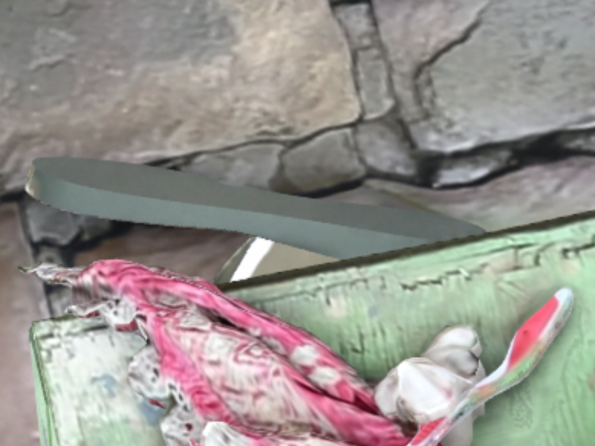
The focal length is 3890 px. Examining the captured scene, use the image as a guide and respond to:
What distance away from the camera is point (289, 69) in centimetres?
222.4

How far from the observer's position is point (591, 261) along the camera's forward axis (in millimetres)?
1718

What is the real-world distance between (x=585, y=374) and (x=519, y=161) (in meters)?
0.519

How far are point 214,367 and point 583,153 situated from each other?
1.904 feet

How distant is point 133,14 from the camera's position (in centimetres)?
223.5

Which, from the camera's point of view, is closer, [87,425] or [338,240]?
[87,425]

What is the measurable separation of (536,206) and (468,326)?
19.87 inches

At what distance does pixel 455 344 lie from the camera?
1.691m

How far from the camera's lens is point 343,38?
223.3cm

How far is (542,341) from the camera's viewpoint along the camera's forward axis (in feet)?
5.554

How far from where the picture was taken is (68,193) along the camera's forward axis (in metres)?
2.112

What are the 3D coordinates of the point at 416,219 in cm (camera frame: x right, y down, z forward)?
(6.6, -0.2, 215.0)

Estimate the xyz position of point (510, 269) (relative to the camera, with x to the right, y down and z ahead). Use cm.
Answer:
(9.4, 2.1, 171.5)

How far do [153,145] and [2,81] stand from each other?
95 millimetres

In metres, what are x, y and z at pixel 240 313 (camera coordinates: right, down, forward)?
(-0.024, 0.039, 1.682)

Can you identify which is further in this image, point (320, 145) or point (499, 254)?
point (320, 145)

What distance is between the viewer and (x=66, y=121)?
2.208 meters

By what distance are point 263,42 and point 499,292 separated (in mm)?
548

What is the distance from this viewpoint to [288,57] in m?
2.227

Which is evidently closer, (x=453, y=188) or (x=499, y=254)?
(x=499, y=254)

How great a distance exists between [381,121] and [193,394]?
56.4 cm
